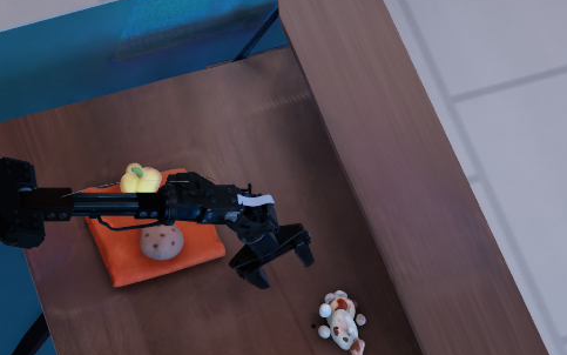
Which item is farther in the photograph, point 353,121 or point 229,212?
point 353,121

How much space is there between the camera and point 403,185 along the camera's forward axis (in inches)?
113.27

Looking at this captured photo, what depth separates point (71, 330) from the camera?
9.544 feet

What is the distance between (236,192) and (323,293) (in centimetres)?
26.9

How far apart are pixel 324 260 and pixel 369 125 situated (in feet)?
0.602

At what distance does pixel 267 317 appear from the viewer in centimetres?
292.0

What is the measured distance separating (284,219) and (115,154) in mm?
243

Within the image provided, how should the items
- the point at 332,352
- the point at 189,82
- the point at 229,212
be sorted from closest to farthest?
the point at 229,212 < the point at 332,352 < the point at 189,82

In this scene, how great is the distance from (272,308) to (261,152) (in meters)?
0.238

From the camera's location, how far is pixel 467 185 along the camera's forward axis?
287.7cm

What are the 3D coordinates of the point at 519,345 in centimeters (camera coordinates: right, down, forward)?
(27.8, 19.7, 275.1)

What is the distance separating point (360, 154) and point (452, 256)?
0.184 metres

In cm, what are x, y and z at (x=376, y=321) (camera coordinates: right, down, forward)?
(11.6, 17.9, 291.7)

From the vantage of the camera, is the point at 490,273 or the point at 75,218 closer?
the point at 490,273

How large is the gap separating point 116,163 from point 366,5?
0.385 meters

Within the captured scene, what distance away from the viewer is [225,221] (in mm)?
2721

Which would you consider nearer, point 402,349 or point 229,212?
point 229,212

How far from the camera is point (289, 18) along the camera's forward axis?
302.2 cm

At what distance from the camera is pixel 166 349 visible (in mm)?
2894

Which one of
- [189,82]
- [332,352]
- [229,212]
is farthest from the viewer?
[189,82]

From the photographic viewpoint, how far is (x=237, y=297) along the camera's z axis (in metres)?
2.936

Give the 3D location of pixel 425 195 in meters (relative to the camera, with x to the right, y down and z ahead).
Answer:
(0.174, 0.022, 2.868)

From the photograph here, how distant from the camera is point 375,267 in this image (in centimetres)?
296.1
